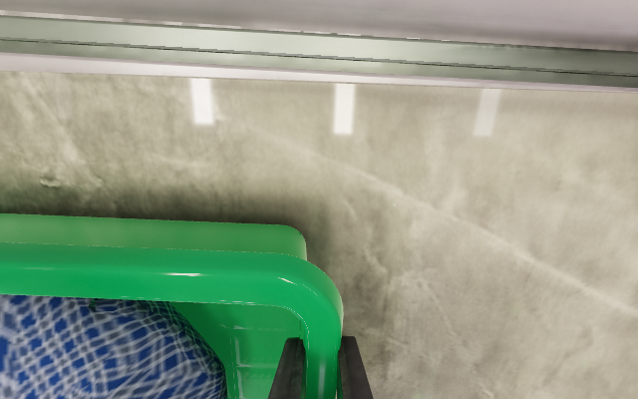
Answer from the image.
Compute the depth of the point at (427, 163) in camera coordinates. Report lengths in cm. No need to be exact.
The depth is 14 centimeters.
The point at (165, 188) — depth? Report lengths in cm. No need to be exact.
14 centimeters.
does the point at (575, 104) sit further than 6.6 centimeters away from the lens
yes
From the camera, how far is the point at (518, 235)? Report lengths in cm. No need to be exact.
It's about 15 centimeters away.
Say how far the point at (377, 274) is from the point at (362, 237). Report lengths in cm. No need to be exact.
My estimate is 2 centimeters.
